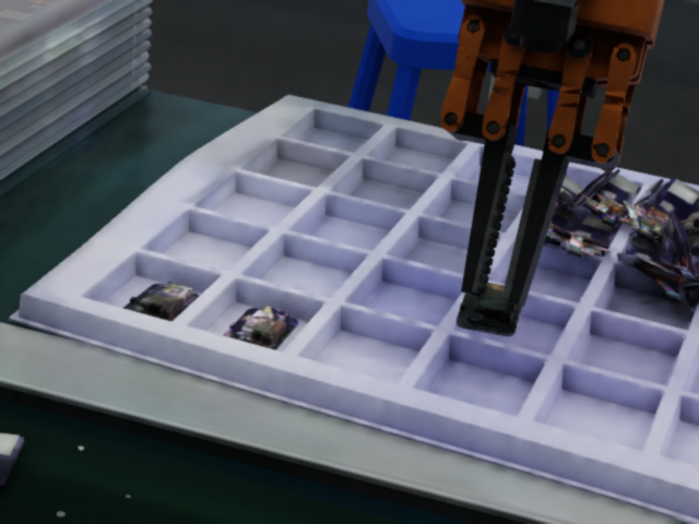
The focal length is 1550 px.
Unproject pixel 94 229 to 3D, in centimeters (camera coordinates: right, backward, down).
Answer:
(-13.4, -81.5, -1.7)

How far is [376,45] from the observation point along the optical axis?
94.69 inches

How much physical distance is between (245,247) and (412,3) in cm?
152.9

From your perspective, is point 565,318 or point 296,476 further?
point 565,318

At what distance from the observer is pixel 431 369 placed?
27.43 inches

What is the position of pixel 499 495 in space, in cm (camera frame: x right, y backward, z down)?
(6.1, -63.0, 9.5)

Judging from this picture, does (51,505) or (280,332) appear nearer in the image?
(51,505)

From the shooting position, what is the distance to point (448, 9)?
227.7 cm

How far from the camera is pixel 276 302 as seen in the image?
0.744 metres

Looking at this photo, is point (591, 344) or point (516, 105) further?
point (591, 344)

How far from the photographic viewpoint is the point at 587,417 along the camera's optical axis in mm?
688

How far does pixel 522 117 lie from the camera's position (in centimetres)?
251.5

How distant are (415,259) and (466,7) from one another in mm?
175

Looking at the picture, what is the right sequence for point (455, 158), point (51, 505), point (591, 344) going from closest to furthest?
1. point (51, 505)
2. point (591, 344)
3. point (455, 158)

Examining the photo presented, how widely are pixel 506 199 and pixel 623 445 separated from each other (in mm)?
122

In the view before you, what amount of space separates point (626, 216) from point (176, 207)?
0.824ft

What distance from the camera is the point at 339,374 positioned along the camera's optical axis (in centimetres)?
67.4

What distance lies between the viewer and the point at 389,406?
660 millimetres

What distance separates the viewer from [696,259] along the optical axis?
0.825 m

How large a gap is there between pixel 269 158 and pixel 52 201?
0.445 feet

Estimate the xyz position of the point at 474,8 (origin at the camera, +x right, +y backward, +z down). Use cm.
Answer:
(5.5, -68.1, -11.2)

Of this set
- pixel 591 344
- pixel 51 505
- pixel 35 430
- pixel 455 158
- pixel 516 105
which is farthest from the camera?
pixel 455 158

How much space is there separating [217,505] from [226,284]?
15.2 cm
